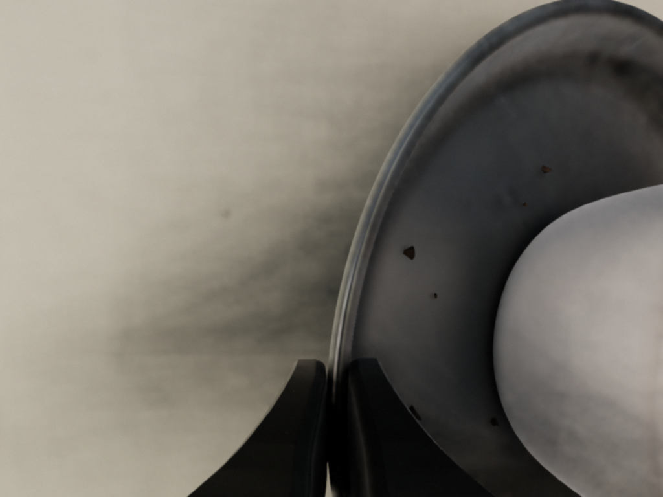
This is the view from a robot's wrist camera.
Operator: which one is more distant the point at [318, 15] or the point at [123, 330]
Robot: the point at [318, 15]
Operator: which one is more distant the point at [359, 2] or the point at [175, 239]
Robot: the point at [359, 2]
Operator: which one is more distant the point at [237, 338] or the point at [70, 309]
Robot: the point at [237, 338]
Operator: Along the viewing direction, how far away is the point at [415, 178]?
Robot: 0.144 meters
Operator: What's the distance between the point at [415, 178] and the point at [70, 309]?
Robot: 0.099 meters
